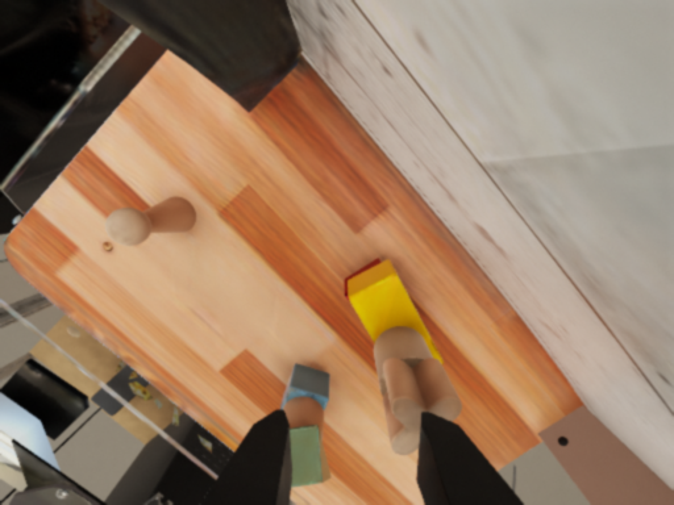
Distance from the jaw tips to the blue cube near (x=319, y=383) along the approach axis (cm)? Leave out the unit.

11.1

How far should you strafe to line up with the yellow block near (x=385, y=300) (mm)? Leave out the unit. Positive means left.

-19

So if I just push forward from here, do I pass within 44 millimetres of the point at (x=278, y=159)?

No.

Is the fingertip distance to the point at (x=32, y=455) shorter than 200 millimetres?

No.

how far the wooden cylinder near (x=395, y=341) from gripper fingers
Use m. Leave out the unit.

0.059

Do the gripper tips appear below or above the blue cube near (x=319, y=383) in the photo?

Below.

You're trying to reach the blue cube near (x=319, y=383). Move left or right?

left

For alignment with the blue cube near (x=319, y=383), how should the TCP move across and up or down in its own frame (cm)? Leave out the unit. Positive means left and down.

(1.9, 6.3)

